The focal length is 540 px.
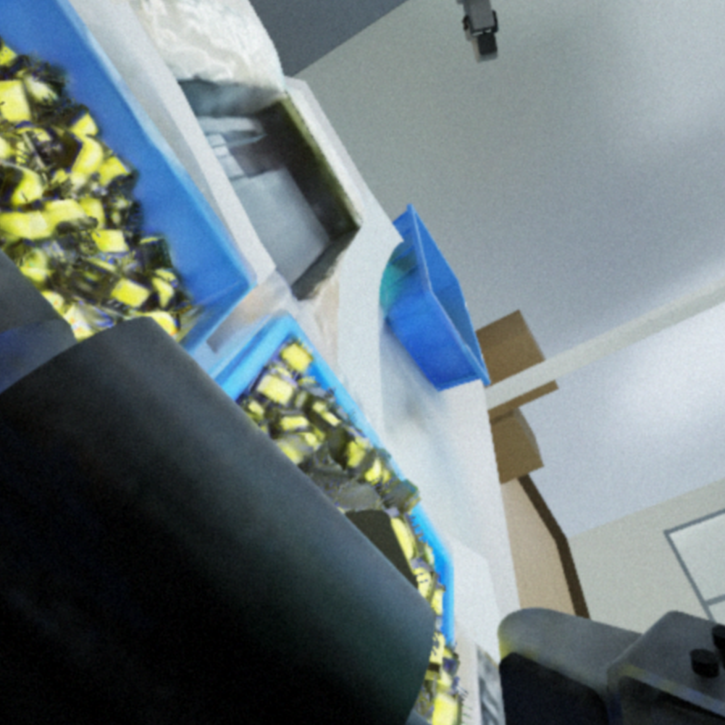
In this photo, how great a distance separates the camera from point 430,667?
242mm

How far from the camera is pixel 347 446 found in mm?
304

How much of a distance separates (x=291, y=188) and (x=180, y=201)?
0.395m

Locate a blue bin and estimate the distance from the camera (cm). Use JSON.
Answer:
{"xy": [417, 322], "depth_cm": 87.9}

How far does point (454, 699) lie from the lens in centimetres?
27.4

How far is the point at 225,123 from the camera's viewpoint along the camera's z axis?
0.586 m

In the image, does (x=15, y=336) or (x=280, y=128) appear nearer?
(x=15, y=336)

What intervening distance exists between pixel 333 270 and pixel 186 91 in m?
0.191

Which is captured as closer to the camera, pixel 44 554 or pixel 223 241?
pixel 44 554

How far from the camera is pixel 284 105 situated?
68.3 centimetres

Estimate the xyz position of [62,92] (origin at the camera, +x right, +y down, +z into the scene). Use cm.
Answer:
(-16.0, -14.6, 29.4)

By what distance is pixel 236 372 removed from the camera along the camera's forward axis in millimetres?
281

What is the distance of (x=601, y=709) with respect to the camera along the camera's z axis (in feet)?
0.296

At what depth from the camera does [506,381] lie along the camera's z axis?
140.3 cm

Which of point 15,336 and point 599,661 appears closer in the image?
point 15,336

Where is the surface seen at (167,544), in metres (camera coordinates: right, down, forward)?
(-0.008, 0.008, 0.024)

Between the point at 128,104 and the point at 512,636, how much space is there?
0.316 m
